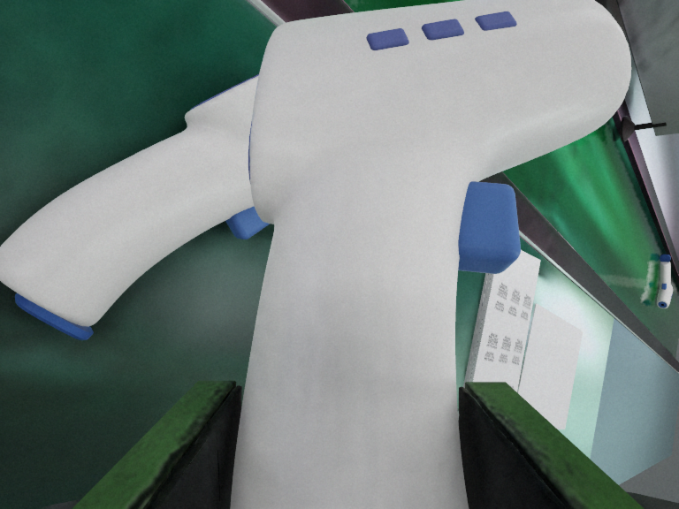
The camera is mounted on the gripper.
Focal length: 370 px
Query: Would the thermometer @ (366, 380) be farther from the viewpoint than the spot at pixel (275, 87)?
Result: no
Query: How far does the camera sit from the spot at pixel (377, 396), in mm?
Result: 54 millimeters
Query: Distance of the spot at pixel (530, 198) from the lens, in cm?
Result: 48.8 centimeters
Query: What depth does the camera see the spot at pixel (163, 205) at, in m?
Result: 0.132 meters
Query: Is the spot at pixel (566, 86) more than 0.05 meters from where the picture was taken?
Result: yes
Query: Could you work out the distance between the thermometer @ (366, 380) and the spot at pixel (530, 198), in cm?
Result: 50.7 centimeters
